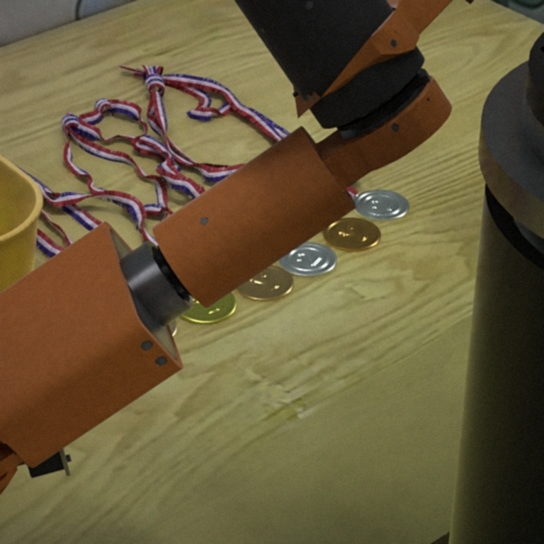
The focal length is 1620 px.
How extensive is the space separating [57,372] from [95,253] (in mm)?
66

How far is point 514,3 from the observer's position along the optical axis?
1.354m

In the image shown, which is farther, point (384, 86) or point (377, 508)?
point (377, 508)

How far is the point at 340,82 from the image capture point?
67.5 centimetres

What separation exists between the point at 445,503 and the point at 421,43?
52.8 centimetres

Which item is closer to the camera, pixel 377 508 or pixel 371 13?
pixel 371 13

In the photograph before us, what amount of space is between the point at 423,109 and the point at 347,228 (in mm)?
368

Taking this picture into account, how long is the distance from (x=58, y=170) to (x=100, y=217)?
0.222ft

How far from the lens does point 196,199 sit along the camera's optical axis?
0.714 metres

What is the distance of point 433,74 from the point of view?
48.64 inches

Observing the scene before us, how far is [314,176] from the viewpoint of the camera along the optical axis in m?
0.694

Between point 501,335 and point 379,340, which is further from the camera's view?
point 379,340

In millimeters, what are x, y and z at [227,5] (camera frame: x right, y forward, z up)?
(-36, 1331, 218)

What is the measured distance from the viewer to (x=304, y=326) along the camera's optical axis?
3.183 ft

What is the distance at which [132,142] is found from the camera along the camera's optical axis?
1.131m

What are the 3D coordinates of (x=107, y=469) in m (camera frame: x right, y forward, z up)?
(-0.088, 0.864, -0.105)

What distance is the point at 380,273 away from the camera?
3.335ft
